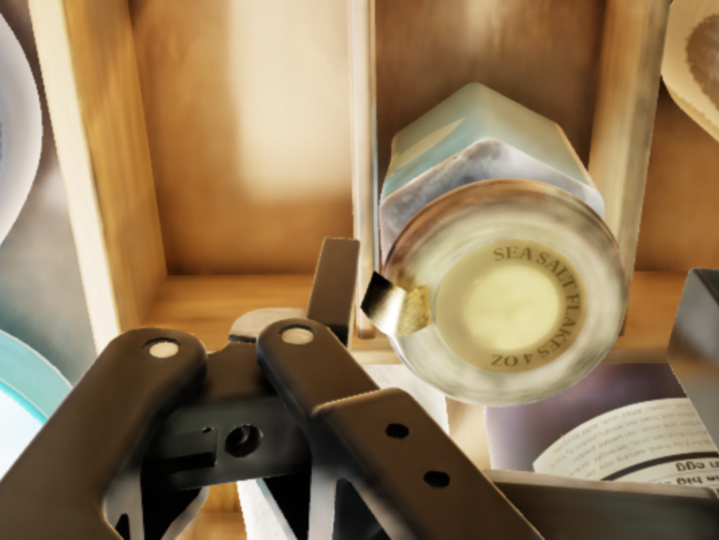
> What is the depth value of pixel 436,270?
About 6.3in from the camera.
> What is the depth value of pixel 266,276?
About 9.8in from the camera.
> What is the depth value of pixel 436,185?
About 6.7in from the camera.
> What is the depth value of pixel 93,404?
About 4.1in from the camera.
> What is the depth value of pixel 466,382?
About 6.7in from the camera.
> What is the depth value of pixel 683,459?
About 7.0in from the camera.
